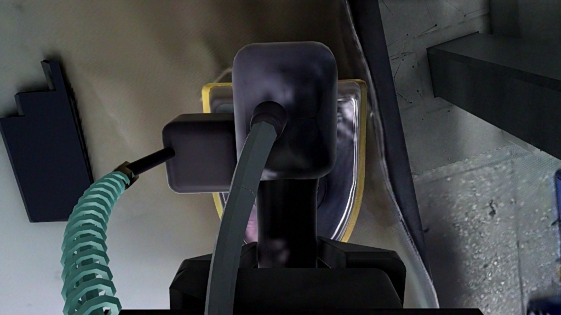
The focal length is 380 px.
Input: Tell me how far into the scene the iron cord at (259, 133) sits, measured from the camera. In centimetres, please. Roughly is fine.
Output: 12 cm, roughly.
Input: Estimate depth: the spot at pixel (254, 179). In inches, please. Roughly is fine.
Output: 4 in or so.
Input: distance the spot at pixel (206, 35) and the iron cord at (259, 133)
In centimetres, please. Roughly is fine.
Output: It comes to 19 cm.
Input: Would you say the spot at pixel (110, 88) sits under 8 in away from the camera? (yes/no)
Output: no
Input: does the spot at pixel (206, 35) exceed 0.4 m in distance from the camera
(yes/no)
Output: no
